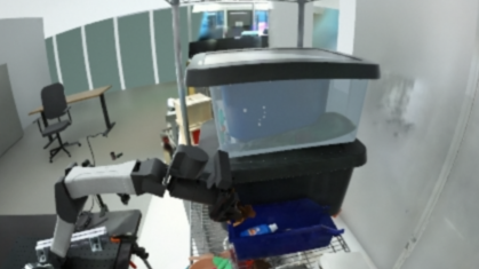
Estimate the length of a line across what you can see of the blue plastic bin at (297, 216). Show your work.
True size ≈ 17.0 cm
Edges: (281, 202), (288, 253)
Apparent size = √((288 - 281)² + (253 - 202)²) = 51 px
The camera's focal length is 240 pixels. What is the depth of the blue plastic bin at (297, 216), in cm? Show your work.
Depth = focal length × true size / apparent size = 240 × 17.0 / 51 = 80.0 cm
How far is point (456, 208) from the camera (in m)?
0.836
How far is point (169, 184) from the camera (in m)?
0.496
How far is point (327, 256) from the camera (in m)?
0.548
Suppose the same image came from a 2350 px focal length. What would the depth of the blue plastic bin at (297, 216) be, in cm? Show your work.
Depth = focal length × true size / apparent size = 2350 × 17.0 / 51 = 783.3 cm
